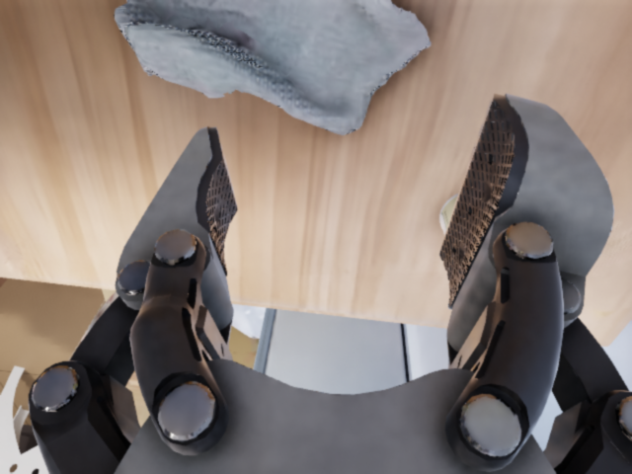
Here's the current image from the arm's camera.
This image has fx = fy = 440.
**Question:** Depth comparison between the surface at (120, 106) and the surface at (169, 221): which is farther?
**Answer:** the surface at (120, 106)

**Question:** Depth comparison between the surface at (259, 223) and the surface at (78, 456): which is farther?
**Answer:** the surface at (259, 223)

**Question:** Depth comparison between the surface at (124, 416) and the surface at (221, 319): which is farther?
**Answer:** the surface at (221, 319)

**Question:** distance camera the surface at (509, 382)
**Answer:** 0.061 metres

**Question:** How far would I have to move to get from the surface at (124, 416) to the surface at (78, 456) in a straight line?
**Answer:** 0.013 metres

